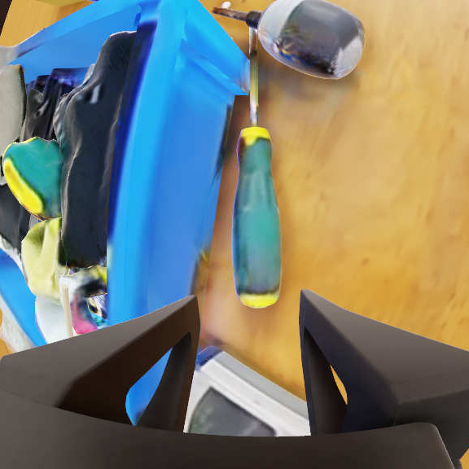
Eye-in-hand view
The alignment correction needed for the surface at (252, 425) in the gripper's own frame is 0.1 cm left and 9.4 cm down.
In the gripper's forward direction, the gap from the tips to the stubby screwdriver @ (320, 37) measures 3.4 cm.
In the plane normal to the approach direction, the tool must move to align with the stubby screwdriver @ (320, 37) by 2.8 cm right and 10.0 cm up.
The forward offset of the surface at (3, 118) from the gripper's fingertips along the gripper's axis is 9.2 cm.
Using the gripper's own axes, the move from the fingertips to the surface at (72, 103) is 7.2 cm left, 7.8 cm up and 2.0 cm forward.
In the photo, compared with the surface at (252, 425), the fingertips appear higher.
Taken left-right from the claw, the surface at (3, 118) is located 19.2 cm left.
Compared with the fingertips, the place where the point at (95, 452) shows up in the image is lower.
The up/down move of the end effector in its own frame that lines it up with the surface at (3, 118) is 8.7 cm up.
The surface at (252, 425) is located 9.4 cm from the end effector's fingertips.
